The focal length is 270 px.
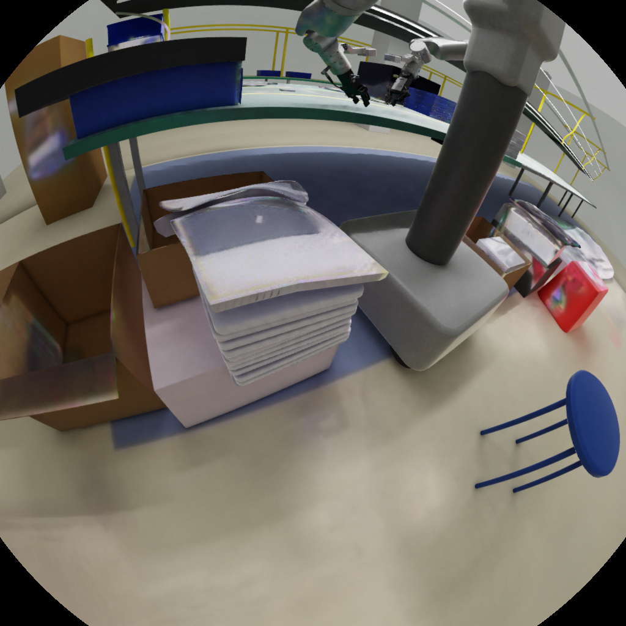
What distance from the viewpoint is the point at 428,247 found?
727 mm

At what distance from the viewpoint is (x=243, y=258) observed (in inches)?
12.85

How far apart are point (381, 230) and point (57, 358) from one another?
1.20 m

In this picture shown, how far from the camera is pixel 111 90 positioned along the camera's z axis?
0.938 feet

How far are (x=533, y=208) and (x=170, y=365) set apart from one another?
6.082ft

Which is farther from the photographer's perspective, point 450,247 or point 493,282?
point 493,282

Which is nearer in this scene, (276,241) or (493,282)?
(276,241)

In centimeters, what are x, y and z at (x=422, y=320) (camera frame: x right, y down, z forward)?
(27.9, 1.8, 64.0)

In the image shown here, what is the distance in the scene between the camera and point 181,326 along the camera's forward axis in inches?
20.28

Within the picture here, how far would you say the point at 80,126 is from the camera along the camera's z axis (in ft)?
0.99

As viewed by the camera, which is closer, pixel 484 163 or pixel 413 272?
pixel 484 163

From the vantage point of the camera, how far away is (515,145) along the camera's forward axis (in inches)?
33.57

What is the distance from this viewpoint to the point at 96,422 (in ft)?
1.75

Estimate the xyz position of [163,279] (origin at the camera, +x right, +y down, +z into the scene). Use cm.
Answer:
(-31.0, -6.9, 48.8)

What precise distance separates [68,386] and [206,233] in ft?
1.23

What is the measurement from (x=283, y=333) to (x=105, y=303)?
0.80 m

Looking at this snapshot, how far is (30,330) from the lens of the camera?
47.6 cm
